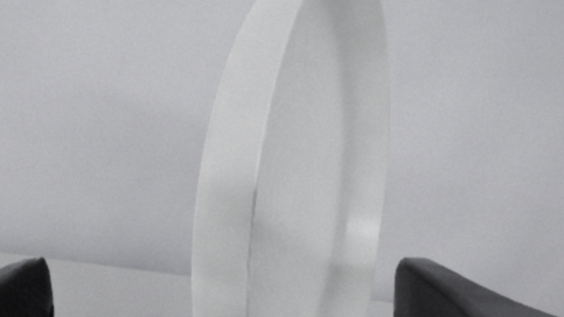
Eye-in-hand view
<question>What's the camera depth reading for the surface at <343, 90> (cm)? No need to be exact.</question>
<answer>31 centimeters</answer>
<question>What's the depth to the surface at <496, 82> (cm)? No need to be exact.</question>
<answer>63 centimeters</answer>
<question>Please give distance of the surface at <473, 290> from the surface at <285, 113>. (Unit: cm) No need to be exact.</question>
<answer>14 centimeters</answer>
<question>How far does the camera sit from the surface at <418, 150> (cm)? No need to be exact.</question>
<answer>64 centimeters</answer>
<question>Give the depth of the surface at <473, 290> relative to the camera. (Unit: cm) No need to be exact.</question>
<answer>11 centimeters</answer>
